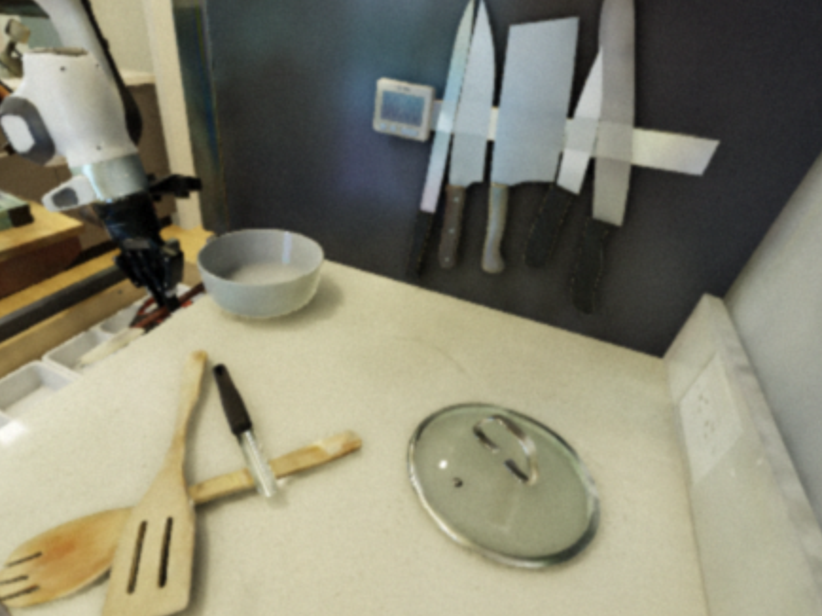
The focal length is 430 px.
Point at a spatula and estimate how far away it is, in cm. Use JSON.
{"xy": [105, 351], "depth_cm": 59.2}
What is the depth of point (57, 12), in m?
0.577
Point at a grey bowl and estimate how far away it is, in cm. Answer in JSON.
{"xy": [245, 268], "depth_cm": 70.3}
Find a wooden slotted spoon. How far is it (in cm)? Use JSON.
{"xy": [72, 556], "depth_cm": 33.2}
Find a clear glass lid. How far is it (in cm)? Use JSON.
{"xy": [508, 484], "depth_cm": 39.2}
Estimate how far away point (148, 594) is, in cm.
30.5
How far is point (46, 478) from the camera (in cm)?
39.1
